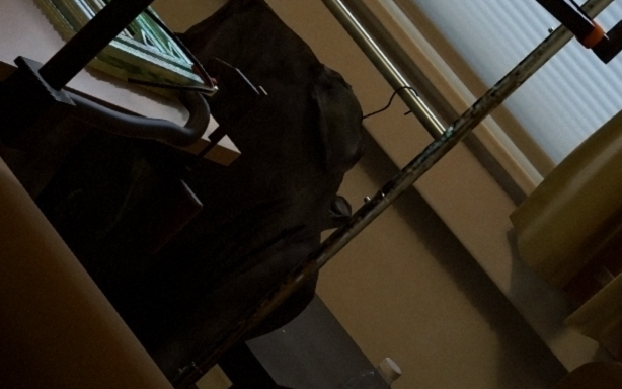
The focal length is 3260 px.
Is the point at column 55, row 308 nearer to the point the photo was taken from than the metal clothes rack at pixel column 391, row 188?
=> yep
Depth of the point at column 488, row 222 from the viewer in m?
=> around 5.40 metres
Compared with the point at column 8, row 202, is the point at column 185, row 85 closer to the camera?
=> nope
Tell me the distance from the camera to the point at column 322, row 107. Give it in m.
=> around 4.47 metres
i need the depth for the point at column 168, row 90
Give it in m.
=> around 3.98 metres
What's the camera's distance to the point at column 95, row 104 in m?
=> around 3.73 metres
